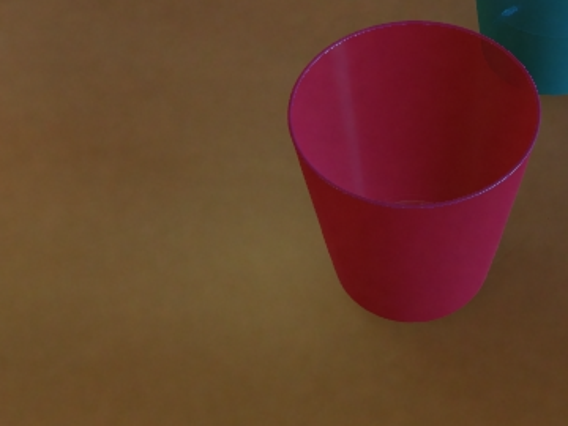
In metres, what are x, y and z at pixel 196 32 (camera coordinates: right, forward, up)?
(-0.039, 0.504, 0.080)

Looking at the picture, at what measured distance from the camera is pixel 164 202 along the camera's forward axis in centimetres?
44.7

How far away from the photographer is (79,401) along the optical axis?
1.297 ft

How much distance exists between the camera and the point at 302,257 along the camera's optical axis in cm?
42.5

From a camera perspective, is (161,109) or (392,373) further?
(161,109)

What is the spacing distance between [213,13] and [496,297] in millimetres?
192

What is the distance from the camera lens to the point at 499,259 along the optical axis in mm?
417

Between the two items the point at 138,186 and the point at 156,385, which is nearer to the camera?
the point at 156,385

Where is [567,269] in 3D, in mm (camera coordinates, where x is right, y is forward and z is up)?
(103, 412, -20)

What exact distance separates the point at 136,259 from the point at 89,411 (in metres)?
0.065

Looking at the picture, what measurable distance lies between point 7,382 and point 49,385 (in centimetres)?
1.6

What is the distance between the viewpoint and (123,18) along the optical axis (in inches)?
20.23

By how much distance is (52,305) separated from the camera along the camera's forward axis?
1.382 feet

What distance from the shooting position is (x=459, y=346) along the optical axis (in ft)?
1.298

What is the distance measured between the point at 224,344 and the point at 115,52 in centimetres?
16.1

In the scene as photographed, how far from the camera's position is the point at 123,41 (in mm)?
504
